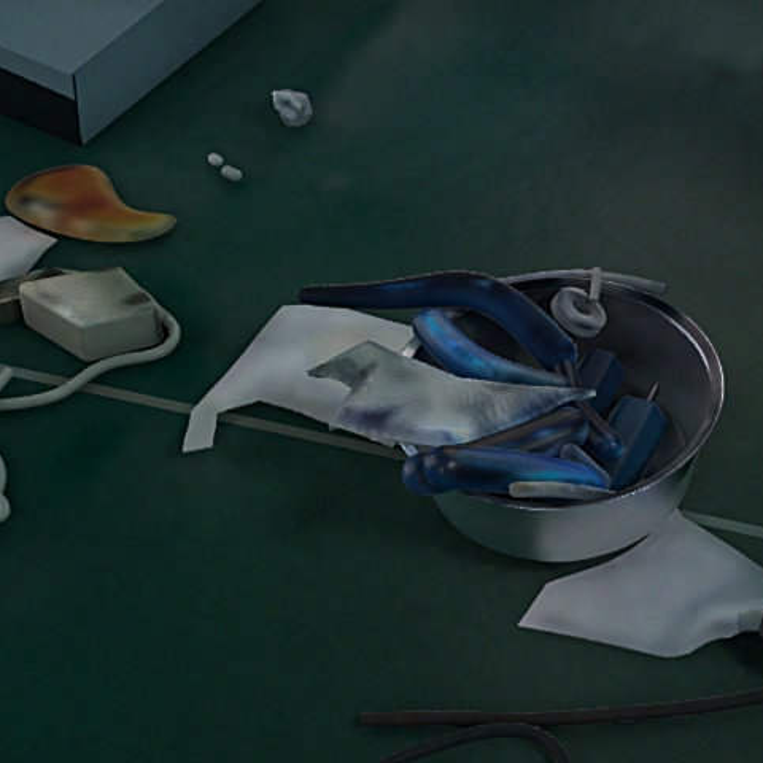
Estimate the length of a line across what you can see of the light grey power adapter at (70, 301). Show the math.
Real span ~ 3.7 cm
Endpoints: (70, 273), (70, 351)
Span in the image = 351 - 273 = 78 px
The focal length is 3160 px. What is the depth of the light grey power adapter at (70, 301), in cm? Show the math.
Distance from the camera = focal length * real span / span in the image = 3160 * 3.7 / 78 = 149.9 cm
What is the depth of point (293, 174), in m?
1.543
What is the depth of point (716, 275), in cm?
145.6
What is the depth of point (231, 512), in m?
1.378
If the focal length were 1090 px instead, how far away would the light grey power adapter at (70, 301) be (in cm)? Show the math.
Distance from the camera = focal length * real span / span in the image = 1090 * 3.7 / 78 = 51.7 cm
